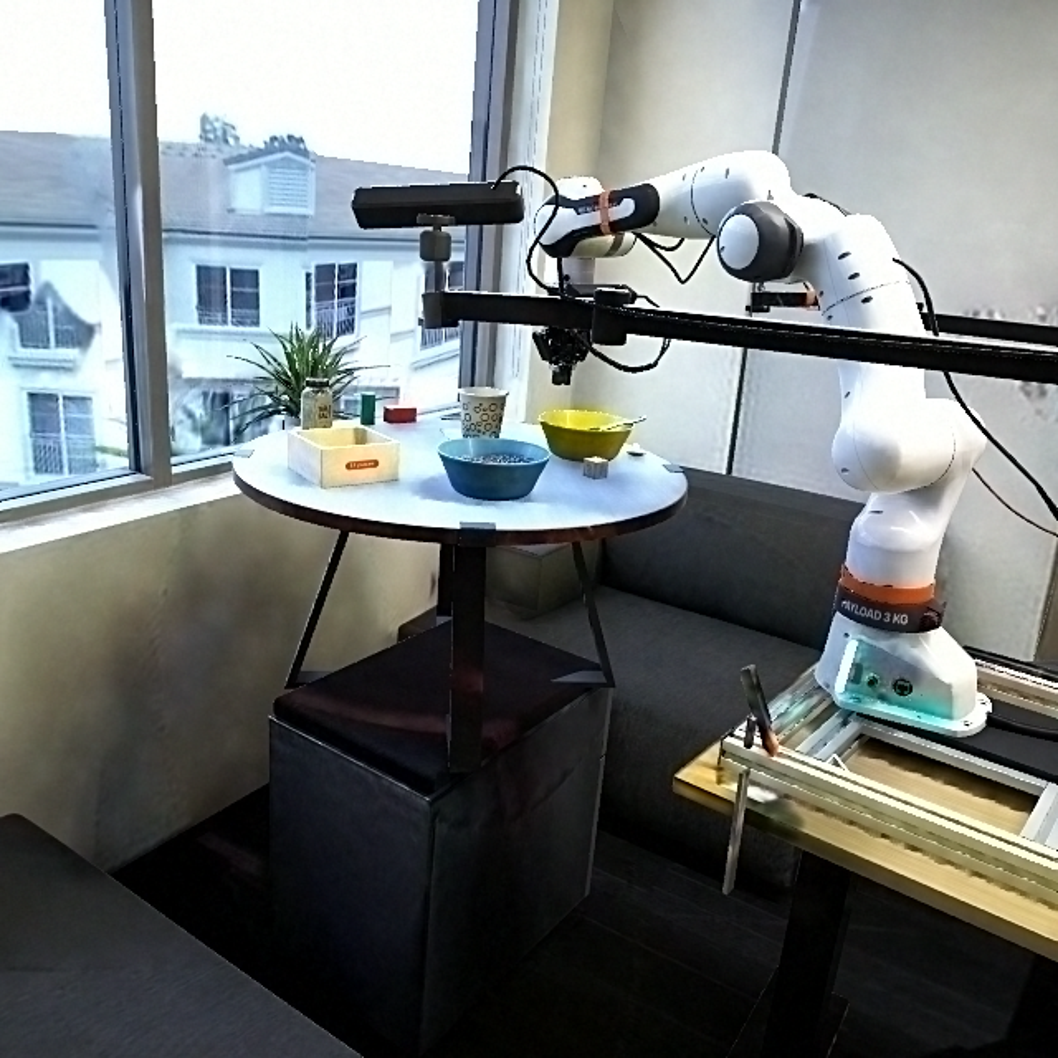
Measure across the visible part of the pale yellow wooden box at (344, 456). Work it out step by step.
Actual size ≈ 18.3 cm
Edges: (287, 461), (400, 452)
Size in the image = √((400 − 287)² + (461 − 452)²) = 113 px
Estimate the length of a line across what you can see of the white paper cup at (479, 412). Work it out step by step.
Actual size ≈ 7.4 cm
Edges: (461, 412), (504, 412)
Size in the image = 504 − 461 = 43 px
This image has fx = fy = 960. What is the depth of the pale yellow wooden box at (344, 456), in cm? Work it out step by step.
Depth = focal length × actual size / size in the image = 960 × 18.3 / 113 = 155.5 cm
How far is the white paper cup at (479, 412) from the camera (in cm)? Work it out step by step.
Depth = focal length × actual size / size in the image = 960 × 7.4 / 43 = 165.2 cm
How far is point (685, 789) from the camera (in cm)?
114.3
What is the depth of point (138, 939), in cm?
142.1
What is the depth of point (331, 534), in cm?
238.7
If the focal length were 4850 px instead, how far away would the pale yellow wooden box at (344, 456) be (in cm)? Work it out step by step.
Depth = focal length × actual size / size in the image = 4850 × 18.3 / 113 = 785.4 cm
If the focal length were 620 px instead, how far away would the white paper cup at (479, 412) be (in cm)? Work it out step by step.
Depth = focal length × actual size / size in the image = 620 × 7.4 / 43 = 106.7 cm
